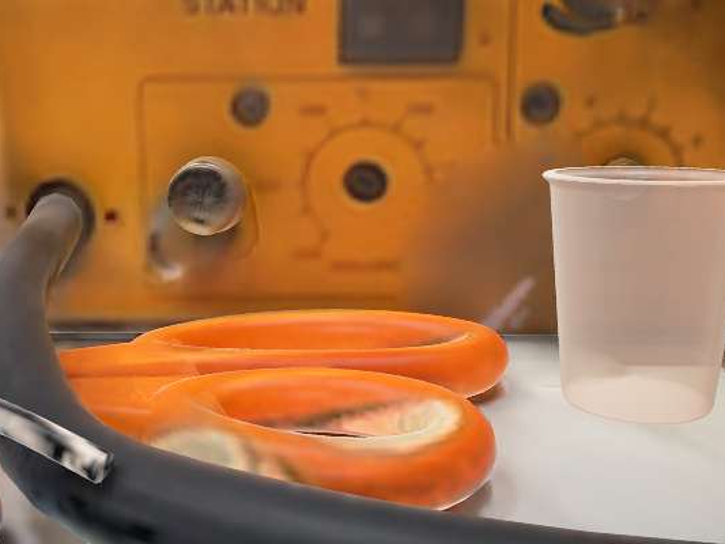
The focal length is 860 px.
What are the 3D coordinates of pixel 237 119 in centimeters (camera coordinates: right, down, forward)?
(-2.8, -3.4, 18.7)

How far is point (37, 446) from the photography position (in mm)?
84

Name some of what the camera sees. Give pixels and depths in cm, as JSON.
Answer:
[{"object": "thin mottled rod", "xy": [57, 448], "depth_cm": 8.4}, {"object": "small plastic cup", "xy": [638, 361], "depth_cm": 13.9}]

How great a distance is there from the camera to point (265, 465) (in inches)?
4.21

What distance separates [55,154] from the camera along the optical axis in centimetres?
19.0

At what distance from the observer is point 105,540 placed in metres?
0.08

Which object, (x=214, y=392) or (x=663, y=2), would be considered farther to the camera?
(x=663, y=2)

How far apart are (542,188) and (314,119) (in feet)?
0.17

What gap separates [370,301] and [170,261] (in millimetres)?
46

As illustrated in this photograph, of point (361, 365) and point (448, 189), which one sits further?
point (448, 189)

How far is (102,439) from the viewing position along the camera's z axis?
3.55 inches

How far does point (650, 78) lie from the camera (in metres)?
0.18

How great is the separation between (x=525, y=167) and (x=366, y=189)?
35mm

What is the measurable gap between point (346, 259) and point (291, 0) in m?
0.06

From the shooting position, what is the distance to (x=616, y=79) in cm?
18.5

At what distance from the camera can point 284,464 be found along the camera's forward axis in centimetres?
10.6

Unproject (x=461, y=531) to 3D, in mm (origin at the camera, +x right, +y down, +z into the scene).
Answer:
(8, 20, 66)
